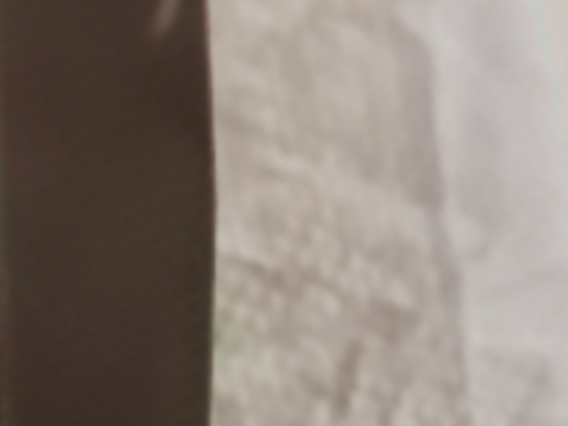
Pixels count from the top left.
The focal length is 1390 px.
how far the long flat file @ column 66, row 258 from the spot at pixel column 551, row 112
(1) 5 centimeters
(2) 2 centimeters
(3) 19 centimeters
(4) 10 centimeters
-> 4
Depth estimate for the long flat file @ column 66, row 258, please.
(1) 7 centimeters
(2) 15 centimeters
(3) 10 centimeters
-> 2
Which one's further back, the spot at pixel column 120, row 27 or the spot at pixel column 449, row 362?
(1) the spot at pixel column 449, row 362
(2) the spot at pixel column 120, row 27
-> 1
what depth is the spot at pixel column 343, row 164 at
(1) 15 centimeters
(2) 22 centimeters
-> 2
